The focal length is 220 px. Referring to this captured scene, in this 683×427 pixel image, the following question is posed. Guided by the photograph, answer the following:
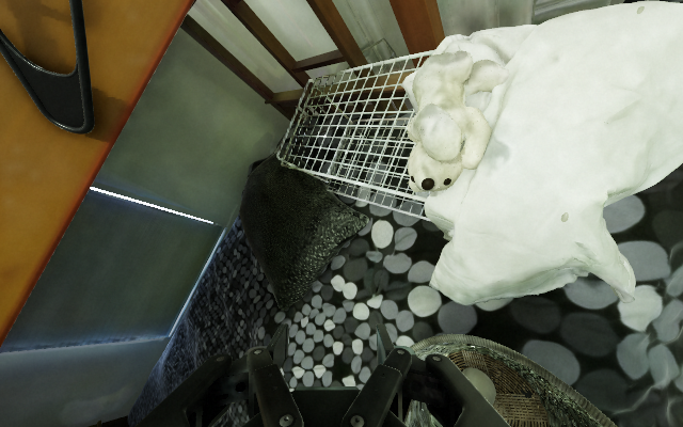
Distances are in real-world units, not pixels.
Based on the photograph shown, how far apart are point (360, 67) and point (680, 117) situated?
1.454 feet

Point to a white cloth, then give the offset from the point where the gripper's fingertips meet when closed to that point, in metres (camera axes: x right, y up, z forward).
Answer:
(569, 83), offset (0.241, 0.231, 0.045)

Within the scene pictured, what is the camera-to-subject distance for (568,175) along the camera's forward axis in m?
0.21

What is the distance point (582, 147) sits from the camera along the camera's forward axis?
0.675 feet

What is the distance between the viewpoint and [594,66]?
21.8 centimetres

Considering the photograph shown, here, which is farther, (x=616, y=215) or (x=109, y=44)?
(x=616, y=215)

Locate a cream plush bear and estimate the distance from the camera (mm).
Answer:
[446, 69], 268 mm

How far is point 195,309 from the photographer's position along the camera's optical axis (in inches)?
48.09

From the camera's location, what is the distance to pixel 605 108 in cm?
20.2

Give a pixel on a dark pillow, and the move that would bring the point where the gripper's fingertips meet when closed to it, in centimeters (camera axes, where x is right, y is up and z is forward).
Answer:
(313, 233), offset (-9.0, 2.9, 56.8)

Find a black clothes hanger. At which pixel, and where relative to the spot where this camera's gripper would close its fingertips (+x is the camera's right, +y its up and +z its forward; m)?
(58, 105), offset (-0.220, 0.185, -0.003)

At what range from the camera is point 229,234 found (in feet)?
4.37

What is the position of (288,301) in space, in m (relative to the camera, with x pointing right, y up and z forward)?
(-0.195, -0.325, 0.797)

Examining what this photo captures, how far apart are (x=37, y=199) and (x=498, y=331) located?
0.73 m

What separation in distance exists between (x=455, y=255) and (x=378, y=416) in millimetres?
268

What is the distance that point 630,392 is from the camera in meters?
0.39

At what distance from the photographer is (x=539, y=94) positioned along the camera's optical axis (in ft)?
0.76

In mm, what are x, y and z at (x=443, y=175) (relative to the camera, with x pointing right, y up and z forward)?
(120, 45, 255)

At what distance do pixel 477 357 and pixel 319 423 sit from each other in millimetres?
543

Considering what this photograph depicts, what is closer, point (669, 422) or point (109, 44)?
point (109, 44)

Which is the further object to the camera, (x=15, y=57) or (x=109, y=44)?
(x=109, y=44)
